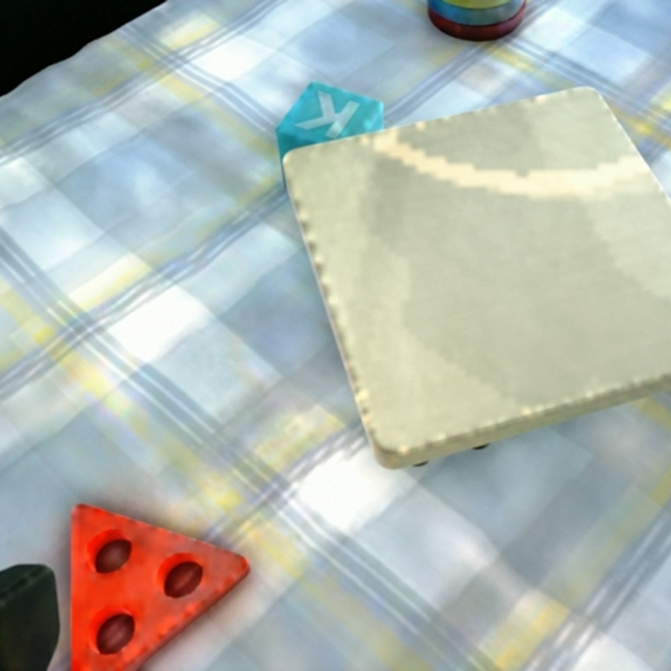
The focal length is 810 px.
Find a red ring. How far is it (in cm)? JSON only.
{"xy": [502, 30], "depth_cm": 35.4}
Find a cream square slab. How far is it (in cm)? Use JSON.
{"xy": [418, 270], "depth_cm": 22.7}
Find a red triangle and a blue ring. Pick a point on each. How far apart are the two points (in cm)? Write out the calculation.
Red triangle: at (152, 561), depth ≈ 22.3 cm
Blue ring: at (447, 9), depth ≈ 34.7 cm
Offset in the image plane ≈ 22.1 cm
Depth offset = 34.7 − 22.3 = 12.4 cm
Distance = √(offset in the image plane² + depth offset²) = √(22.1² + 12.4²) = 25.3 cm
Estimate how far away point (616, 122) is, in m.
0.260
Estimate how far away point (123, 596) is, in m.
0.217
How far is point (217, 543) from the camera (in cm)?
23.2
